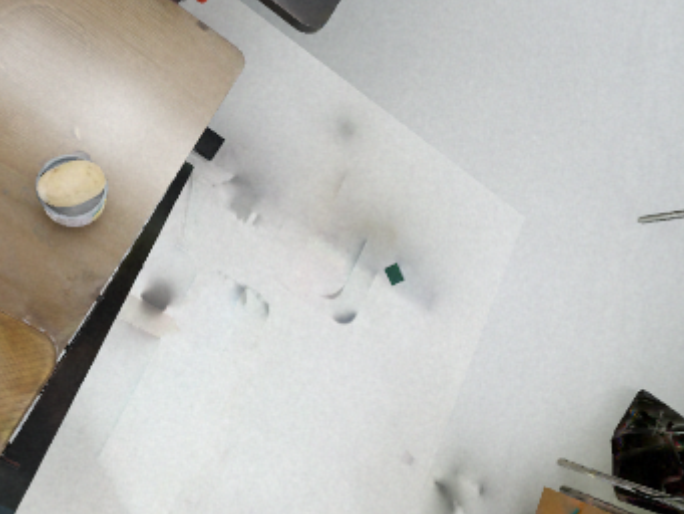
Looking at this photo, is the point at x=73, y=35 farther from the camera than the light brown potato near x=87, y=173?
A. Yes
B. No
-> A
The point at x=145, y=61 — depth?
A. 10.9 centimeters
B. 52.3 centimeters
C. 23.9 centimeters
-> B
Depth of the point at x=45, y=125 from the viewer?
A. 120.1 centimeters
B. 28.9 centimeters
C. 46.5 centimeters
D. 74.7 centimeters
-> C
